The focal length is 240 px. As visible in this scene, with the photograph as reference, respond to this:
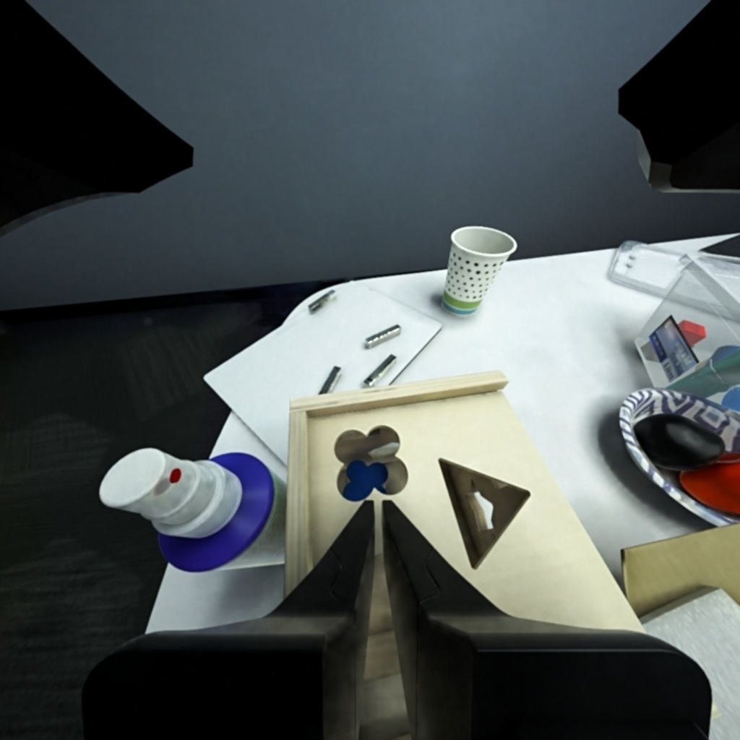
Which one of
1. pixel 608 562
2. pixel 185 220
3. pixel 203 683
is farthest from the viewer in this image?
pixel 185 220

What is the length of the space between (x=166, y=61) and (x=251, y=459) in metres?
1.578

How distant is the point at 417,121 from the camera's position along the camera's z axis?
113.3 centimetres

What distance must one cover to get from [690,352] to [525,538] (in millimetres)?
348

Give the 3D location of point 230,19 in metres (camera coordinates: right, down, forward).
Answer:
(-0.497, -1.246, 0.840)

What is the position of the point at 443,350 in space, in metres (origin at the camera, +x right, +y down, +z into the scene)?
(0.112, -0.029, 0.361)

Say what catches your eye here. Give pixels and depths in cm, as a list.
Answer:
- black toy food [686,444]: 22.2 cm
- patterned paper cup [472,285]: 35.2 cm

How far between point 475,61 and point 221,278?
1.685m

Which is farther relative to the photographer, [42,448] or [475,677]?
[42,448]

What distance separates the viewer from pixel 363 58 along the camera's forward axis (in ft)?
3.149

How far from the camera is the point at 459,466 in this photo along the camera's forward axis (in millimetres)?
134

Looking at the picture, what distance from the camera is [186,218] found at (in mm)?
1262

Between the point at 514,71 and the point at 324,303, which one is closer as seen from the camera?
the point at 324,303

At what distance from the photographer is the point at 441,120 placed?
1147 millimetres

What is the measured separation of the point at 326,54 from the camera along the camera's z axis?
36.86 inches

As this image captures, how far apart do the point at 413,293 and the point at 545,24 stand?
1531mm

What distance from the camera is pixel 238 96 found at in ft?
3.204

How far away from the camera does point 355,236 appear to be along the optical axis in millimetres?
1493
